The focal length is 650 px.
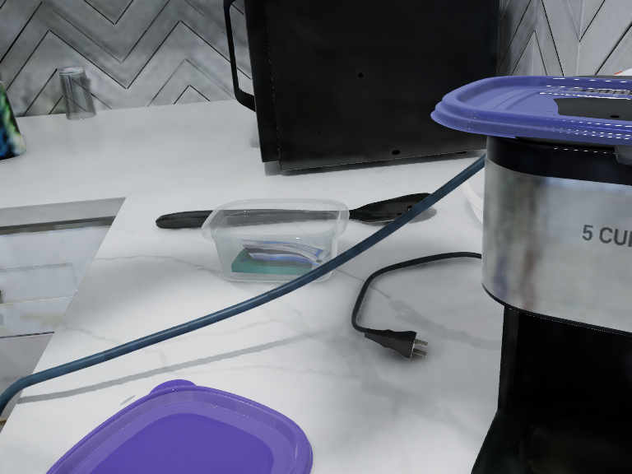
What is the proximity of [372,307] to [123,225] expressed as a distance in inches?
16.02

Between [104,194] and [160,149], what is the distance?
0.781 feet

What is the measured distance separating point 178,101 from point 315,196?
765 millimetres

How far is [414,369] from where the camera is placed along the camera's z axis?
1.802 feet

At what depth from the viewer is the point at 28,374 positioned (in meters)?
1.126

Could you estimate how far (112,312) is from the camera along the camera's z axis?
672 millimetres

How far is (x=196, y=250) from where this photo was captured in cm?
79.7

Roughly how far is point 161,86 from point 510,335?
4.345 feet

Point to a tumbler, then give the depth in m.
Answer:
(80, 92), 1.473 m

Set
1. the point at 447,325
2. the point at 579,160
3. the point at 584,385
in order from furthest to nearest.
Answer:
1. the point at 447,325
2. the point at 584,385
3. the point at 579,160

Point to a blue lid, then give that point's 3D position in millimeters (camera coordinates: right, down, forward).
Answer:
[512, 94], at (102, -74, 339)

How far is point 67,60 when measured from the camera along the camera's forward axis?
151.6 cm

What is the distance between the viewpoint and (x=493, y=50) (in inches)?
38.43

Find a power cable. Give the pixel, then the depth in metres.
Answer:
(239, 309), 0.552 metres

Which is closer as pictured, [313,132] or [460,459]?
[460,459]

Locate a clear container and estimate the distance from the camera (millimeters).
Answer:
[255, 232], 770 millimeters

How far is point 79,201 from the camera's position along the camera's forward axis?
38.99 inches

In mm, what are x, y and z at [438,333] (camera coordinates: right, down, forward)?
(112, 89, 597)

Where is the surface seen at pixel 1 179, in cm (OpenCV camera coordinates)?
(-53.9, -9.8, 111.3)

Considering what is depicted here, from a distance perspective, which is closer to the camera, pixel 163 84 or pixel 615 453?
pixel 615 453

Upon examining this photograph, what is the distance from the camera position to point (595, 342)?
41.2 cm
